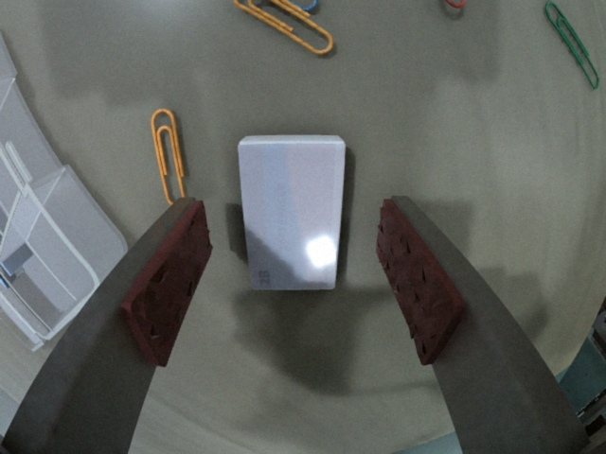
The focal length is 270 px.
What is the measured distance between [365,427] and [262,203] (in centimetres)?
21.7

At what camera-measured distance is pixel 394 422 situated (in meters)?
0.182

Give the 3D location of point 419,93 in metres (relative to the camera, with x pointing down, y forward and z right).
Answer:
(-0.041, 0.070, 0.036)

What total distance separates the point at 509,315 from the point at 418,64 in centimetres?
7.1

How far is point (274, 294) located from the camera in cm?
10.5

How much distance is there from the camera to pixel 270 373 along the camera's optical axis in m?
0.133

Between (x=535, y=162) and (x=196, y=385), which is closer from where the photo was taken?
(x=535, y=162)

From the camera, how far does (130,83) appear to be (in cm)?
6.6

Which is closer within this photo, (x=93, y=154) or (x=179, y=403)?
(x=93, y=154)

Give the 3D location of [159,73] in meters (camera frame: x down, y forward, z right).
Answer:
(-0.047, 0.065, -0.043)

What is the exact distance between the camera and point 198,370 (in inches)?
5.25

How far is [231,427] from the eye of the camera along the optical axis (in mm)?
179

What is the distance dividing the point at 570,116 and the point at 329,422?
0.242 m

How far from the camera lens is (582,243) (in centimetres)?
10.0

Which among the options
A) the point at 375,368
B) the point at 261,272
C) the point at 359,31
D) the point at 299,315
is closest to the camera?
the point at 359,31

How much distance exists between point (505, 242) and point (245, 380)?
15.3 cm

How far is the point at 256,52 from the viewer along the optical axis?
0.213 ft
